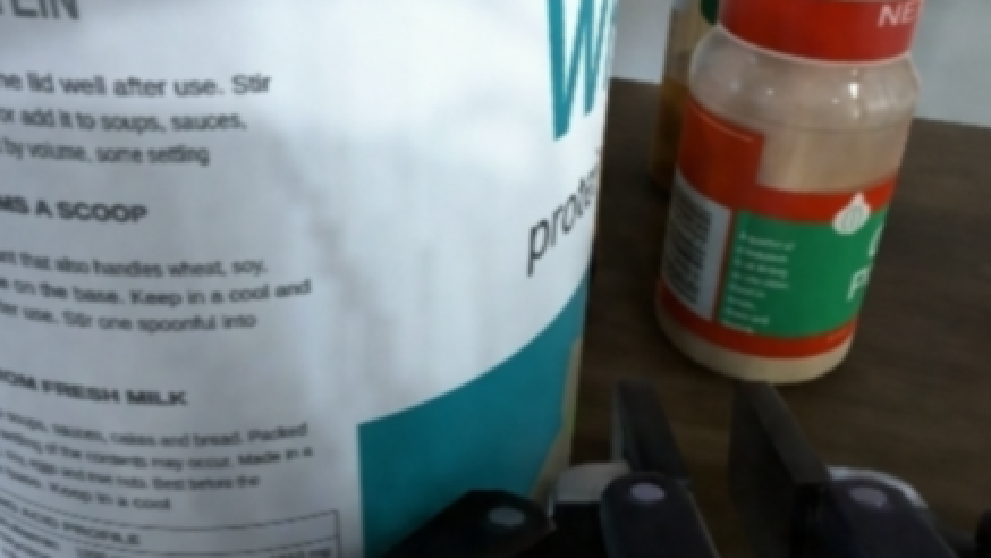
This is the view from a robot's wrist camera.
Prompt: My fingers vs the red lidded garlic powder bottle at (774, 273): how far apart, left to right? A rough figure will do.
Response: 1 inch right, roughly.

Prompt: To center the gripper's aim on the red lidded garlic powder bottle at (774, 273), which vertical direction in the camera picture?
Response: In the picture, up.

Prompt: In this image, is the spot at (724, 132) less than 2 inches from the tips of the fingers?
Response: no

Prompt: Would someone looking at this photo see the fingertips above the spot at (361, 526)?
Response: Yes.

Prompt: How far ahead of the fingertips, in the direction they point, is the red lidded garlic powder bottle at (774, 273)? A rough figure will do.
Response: 2 inches along the approach axis.

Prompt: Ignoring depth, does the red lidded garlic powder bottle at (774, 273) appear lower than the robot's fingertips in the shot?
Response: No.

